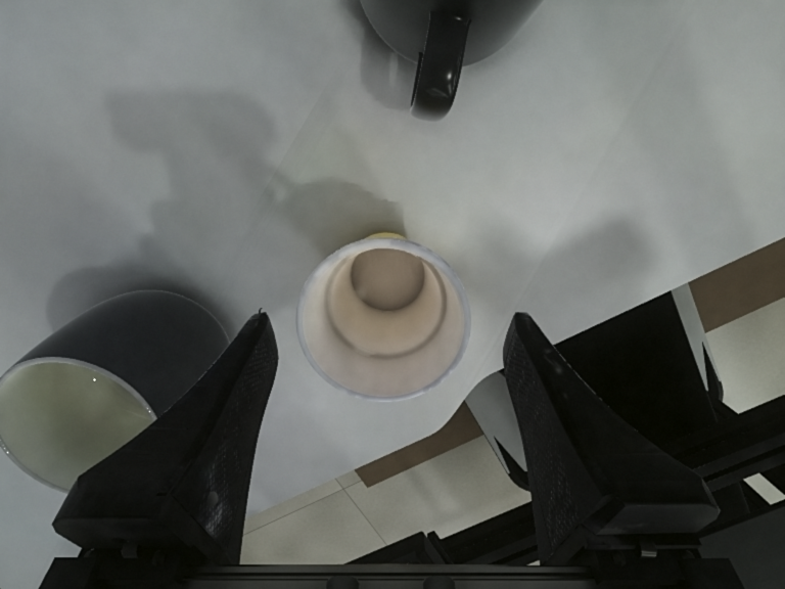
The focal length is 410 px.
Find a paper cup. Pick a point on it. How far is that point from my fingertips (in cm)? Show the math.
Where the fingertips would meet: pixel (390, 331), depth ≈ 14.6 cm
Paper cup: pixel (385, 289), depth ≈ 24.8 cm
Forward = object depth − fingertip depth = 24.8 − 14.6 = 10.2 cm
Right of the fingertips ≈ -0.3 cm
Down from the fingertips ≈ -1.6 cm
Distance = √(forward² + right² + down²) = √(10.2² + (-0.3)² + (-1.6)²) = 10.3 cm
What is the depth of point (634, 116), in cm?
22.7
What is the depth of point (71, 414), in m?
0.233
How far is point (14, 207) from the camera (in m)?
0.240
